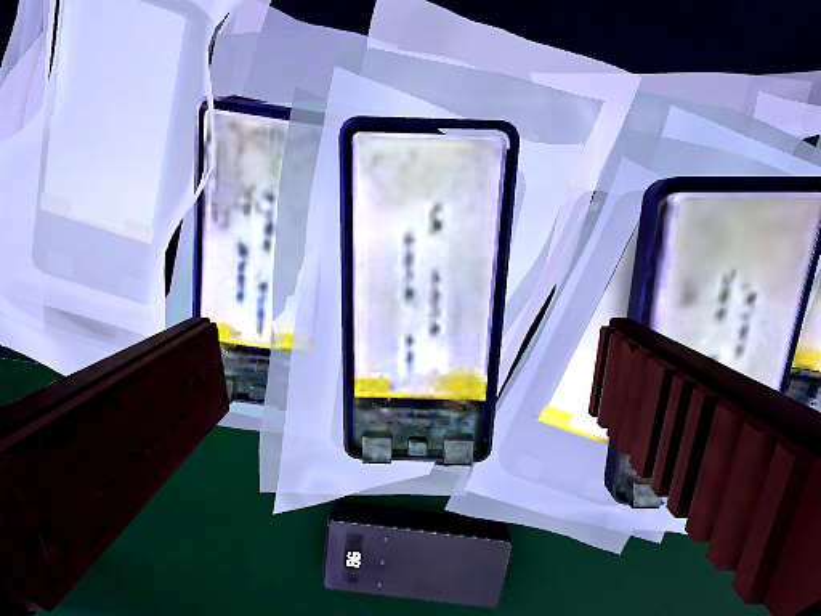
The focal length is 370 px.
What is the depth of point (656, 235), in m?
0.14
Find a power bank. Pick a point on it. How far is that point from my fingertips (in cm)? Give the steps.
Where the fingertips would meet: at (408, 367), depth ~ 8.0 cm
Power bank: at (477, 563), depth ~ 27.5 cm
Forward = object depth - fingertip depth = 27.5 - 8.0 = 19.5 cm
Right of the fingertips ~ 5.0 cm
Down from the fingertips ~ 17.8 cm
Total distance = sqrt(forward**2 + right**2 + down**2) = sqrt(19.5**2 + 5.0**2 + 17.8**2) = 26.9 cm
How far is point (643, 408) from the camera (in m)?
0.06
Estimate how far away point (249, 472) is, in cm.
28.5
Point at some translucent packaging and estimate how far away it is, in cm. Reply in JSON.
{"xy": [679, 125], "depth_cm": 15.0}
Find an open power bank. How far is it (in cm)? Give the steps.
Location: (443, 281)
Edge pixels: (419, 461), (429, 118)
Size in pixels = sqrt((429 - 419)**2 + (461 - 118)**2) = 343 px
Physical size ~ 14.1 cm
Distance = focal length * physical size / size in pixels = 370 * 14.1 / 343 = 15.2 cm
